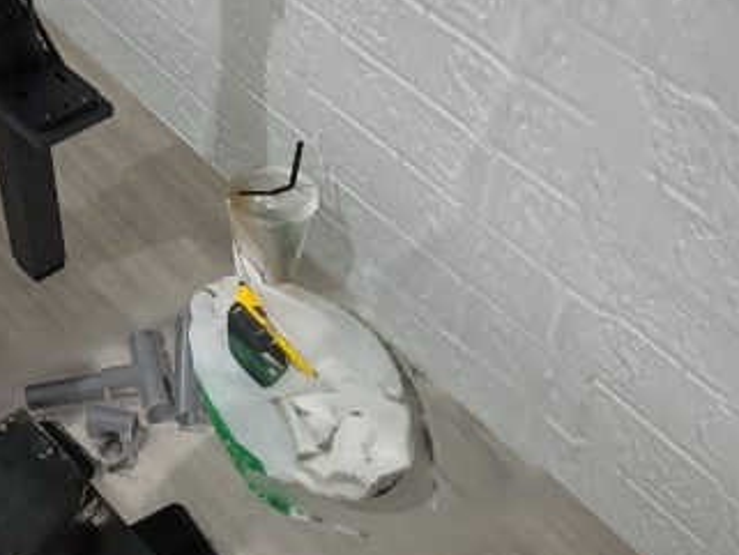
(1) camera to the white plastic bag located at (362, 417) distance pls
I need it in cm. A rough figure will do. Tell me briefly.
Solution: That's 103 cm.
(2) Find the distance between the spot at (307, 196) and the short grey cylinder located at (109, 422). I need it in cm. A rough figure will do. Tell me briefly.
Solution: Estimated: 30 cm.
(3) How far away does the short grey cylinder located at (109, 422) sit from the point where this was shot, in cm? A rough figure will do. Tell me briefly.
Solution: It's about 101 cm away.
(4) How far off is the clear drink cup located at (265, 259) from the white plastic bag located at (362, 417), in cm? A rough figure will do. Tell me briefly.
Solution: Just about 21 cm.
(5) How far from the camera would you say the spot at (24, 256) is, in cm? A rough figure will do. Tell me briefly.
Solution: Maybe 113 cm.
